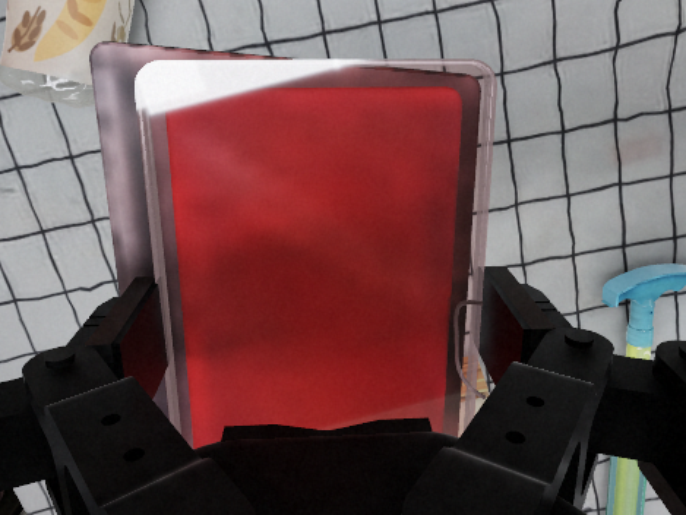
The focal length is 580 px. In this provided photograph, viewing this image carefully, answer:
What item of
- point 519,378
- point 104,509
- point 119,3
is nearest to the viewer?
point 104,509

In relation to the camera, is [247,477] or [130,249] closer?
[247,477]

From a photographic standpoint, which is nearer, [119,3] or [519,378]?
[519,378]

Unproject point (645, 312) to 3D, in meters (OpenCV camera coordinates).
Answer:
(0.221, 0.040, 0.422)

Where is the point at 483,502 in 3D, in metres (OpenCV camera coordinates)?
(0.015, 0.025, 0.061)

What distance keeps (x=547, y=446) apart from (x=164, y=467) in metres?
0.047

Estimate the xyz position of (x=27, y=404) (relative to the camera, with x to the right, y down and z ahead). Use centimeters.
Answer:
(-5.3, 2.5, 10.1)

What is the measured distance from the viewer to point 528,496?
0.203 feet

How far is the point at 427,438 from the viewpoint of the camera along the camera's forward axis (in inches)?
3.31

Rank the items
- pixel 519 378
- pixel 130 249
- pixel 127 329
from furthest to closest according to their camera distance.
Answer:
pixel 130 249, pixel 127 329, pixel 519 378

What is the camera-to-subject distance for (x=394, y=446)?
8.2 centimetres

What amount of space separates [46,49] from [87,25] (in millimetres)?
26

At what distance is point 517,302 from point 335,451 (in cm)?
6.1

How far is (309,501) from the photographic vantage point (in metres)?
0.073

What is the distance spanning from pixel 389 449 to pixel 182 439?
28 millimetres

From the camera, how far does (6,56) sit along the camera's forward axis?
0.327 m

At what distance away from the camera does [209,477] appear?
0.065 meters

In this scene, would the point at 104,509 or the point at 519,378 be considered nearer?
the point at 104,509

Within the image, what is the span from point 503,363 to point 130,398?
79 millimetres

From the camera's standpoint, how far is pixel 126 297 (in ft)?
0.430

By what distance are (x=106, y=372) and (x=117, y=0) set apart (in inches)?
11.79

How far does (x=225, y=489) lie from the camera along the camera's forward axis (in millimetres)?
64

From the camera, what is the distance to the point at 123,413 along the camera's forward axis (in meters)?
0.081
